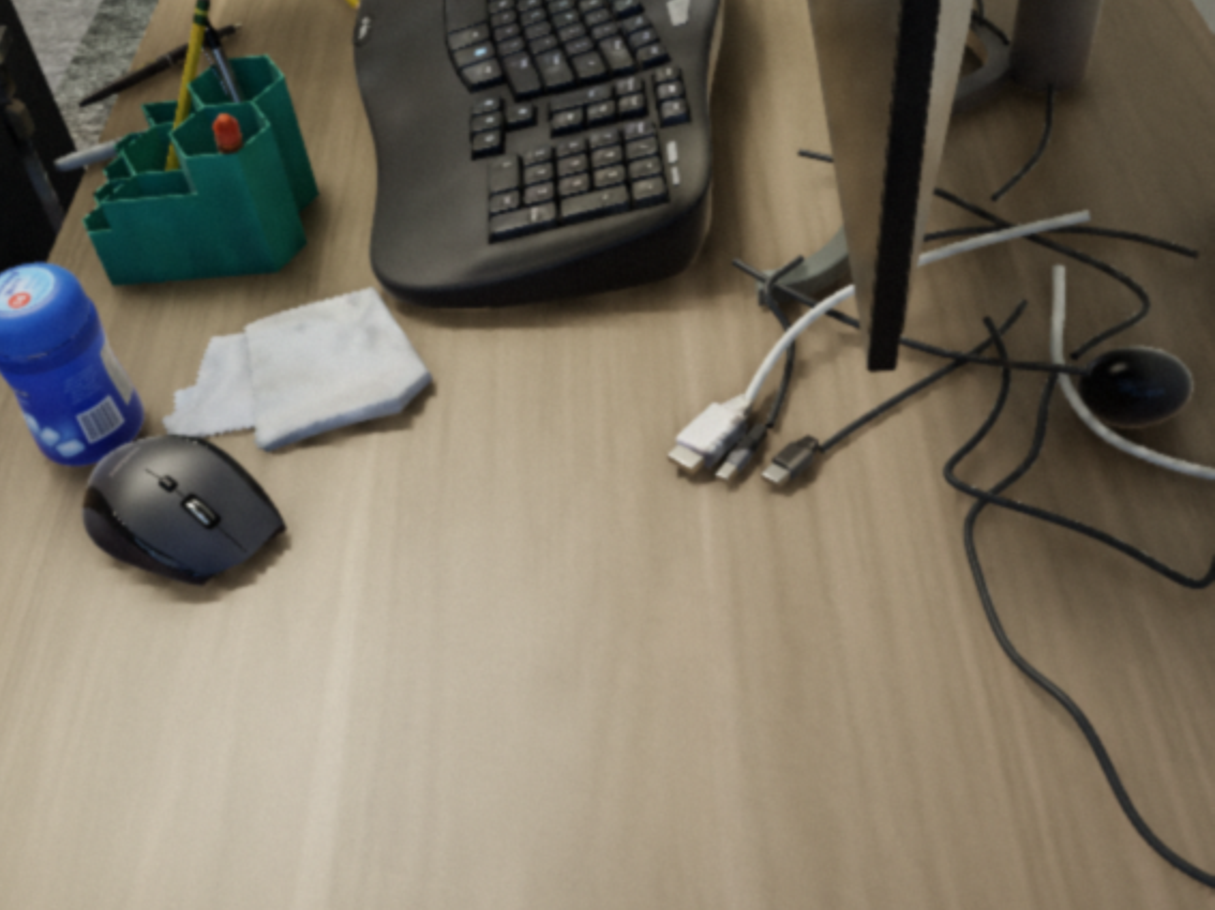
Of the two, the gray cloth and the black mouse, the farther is the gray cloth.
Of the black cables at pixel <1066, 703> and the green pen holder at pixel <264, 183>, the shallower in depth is the black cables.
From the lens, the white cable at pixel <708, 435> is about 65.6 centimetres away.
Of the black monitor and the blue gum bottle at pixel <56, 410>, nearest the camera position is the black monitor.
